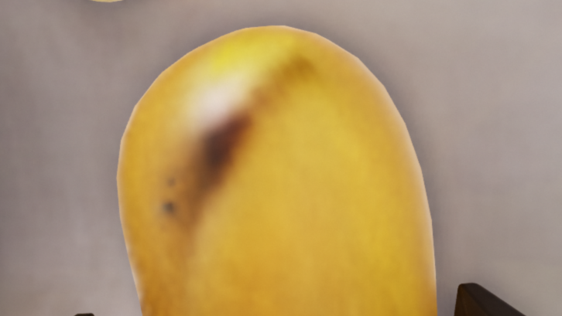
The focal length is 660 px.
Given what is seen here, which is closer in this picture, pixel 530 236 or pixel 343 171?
pixel 343 171

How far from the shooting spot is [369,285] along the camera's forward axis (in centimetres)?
8.4

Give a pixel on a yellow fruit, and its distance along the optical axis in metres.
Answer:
(307,201), 0.082 metres

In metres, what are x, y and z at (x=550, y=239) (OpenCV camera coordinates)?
(0.049, 0.015, 0.118)

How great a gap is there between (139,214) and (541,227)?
72mm

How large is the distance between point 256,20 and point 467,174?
0.156 feet

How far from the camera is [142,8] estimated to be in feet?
0.415

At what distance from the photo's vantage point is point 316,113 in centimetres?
8.3

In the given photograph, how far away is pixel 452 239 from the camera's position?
12.4cm

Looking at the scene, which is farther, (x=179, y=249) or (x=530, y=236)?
(x=530, y=236)

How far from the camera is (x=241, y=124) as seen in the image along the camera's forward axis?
84 millimetres

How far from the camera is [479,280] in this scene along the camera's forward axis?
0.125 m

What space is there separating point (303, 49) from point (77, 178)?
75 millimetres

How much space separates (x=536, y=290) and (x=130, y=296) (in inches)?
3.43

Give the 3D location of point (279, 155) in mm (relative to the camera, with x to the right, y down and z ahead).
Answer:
(0, 0, 83)

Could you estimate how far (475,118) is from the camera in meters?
0.115

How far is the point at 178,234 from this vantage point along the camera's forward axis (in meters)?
0.086

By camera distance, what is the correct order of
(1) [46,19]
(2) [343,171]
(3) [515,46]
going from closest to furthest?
(2) [343,171] < (3) [515,46] < (1) [46,19]
